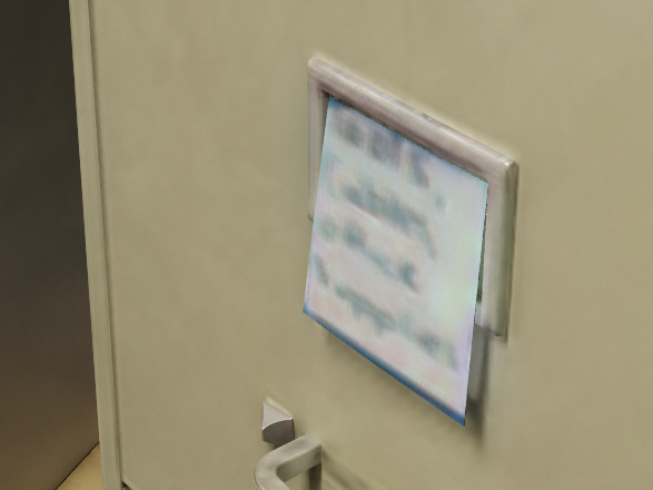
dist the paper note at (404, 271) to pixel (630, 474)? 0.092 metres
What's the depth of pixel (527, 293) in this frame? 0.471 metres
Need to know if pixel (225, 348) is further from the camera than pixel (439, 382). Yes
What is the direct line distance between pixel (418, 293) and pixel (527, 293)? 0.041 metres
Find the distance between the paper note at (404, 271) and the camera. 0.504 metres
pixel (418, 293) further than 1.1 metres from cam No
